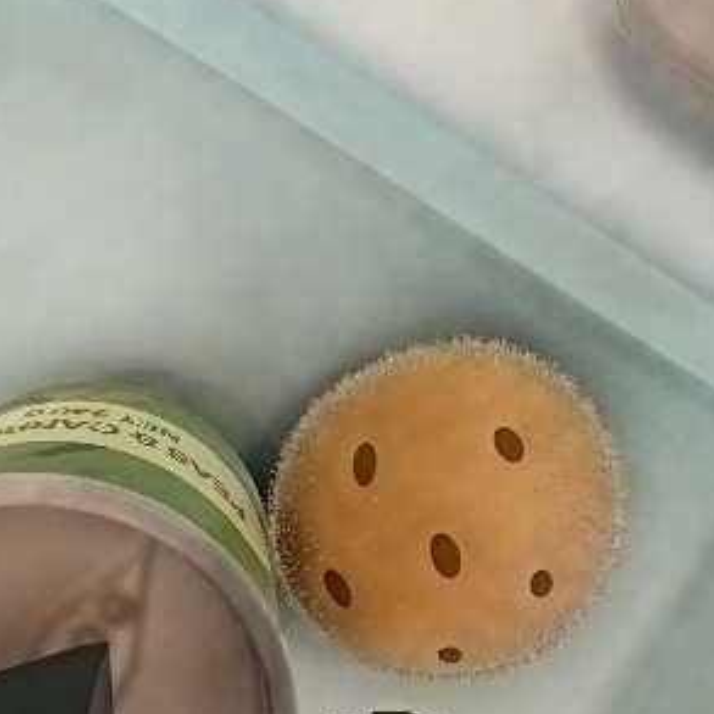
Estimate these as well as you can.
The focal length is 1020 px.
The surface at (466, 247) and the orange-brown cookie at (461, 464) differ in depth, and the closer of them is the orange-brown cookie at (461, 464).
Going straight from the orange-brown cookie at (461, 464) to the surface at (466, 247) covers 4.2 cm.
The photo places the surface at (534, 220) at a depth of 13.9 cm.
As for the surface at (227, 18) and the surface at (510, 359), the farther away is the surface at (510, 359).
